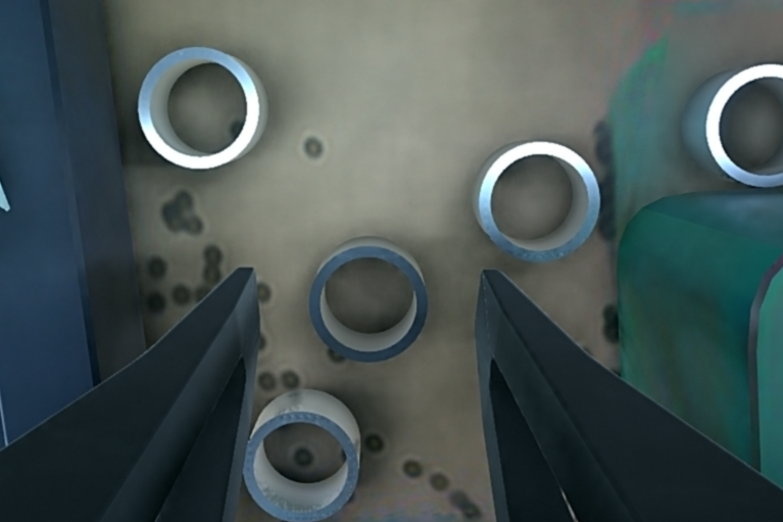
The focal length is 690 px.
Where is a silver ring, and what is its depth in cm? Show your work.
Location: (387, 343)
Opposite edges: (368, 235), (368, 362)
Size in pixels = 362 - 235 = 127 px
True size ≈ 2.5 cm
Distance from the camera = focal length * true size / size in pixels = 690 * 2.5 / 127 = 13.6 cm
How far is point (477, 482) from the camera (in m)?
0.152
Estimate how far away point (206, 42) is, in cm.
14.5
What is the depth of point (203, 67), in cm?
14.5
